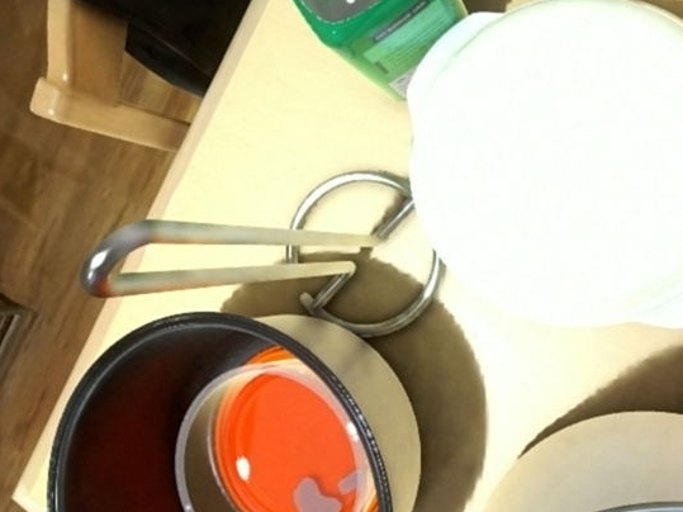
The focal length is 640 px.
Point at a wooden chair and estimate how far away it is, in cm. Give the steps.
Location: (74, 95)
Edge pixels: (99, 132), (127, 25)
Apparent span = √((127 - 99)² + (132 - 25)²) = 111 px
Real span ≈ 9.6 cm
Depth = focal length × real span / apparent span = 640 × 9.6 / 111 = 55.4 cm
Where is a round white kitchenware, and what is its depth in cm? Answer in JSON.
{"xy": [597, 132], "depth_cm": 34.0}
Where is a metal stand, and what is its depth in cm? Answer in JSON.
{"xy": [105, 285], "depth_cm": 23.6}
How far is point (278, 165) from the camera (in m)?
0.554
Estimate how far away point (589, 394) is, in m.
0.471
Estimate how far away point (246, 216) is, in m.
0.560
